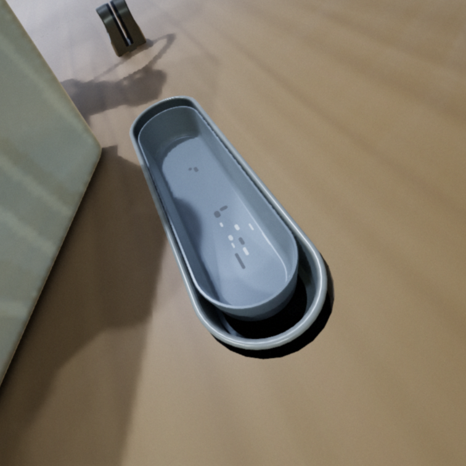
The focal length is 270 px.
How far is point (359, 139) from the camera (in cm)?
15.2
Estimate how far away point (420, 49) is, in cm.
18.0
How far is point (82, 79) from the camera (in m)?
0.337
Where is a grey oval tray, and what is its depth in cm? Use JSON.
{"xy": [226, 220], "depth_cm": 18.2}
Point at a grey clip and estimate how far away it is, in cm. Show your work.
Position in the image: (132, 33)
Opposite edges: (107, 33), (133, 19)
Apparent size = sqrt((133 - 107)^2 + (33 - 19)^2) = 30 px
True size: about 3.5 cm
Depth = focal length * true size / apparent size = 270 * 3.5 / 30 = 31.5 cm
